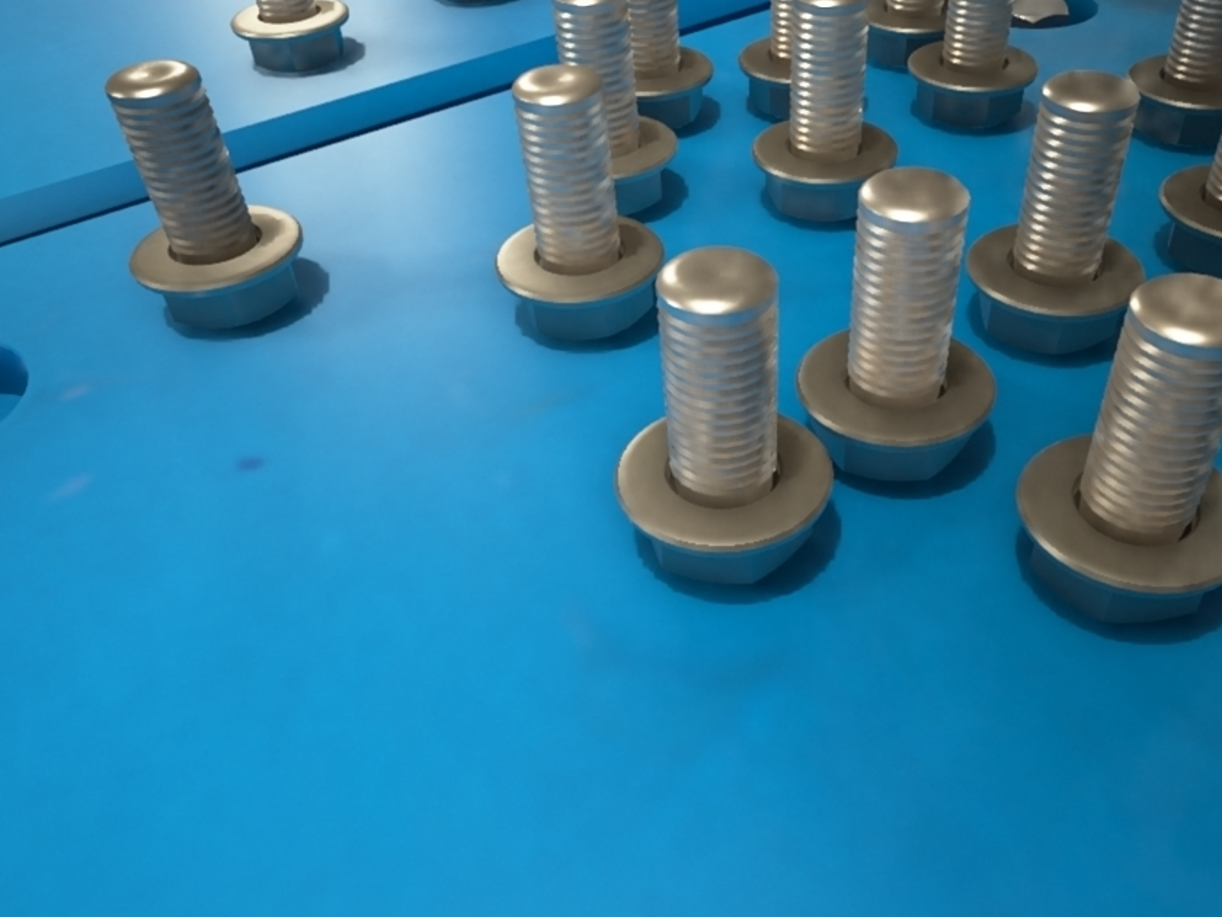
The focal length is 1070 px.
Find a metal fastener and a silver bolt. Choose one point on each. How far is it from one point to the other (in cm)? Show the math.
Metal fastener: at (704, 529), depth ≈ 15.3 cm
Silver bolt: at (581, 163), depth ≈ 19.0 cm
Gap across the image ≈ 6.7 cm
Depth gap = 19.0 - 15.3 = 3.7 cm
Distance = √(gap across the image² + depth gap²) = √(6.7² + 3.7²) = 7.7 cm
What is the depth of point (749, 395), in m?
0.145
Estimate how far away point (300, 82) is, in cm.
30.6
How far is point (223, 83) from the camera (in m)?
0.307
